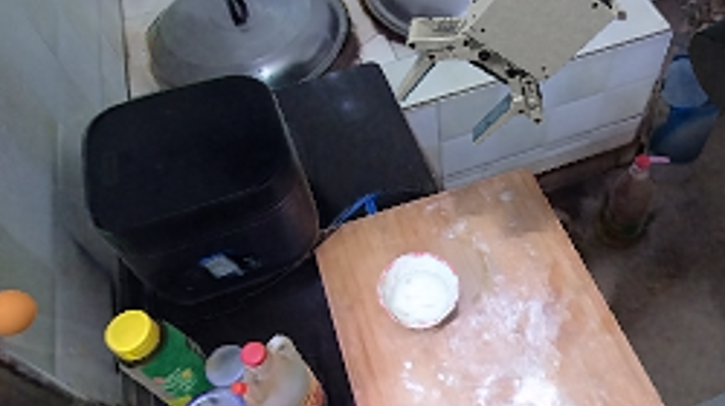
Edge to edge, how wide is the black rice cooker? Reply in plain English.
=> In reality, the black rice cooker is 28.4cm wide.
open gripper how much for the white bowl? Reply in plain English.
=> The true width of the white bowl is 11.4cm.
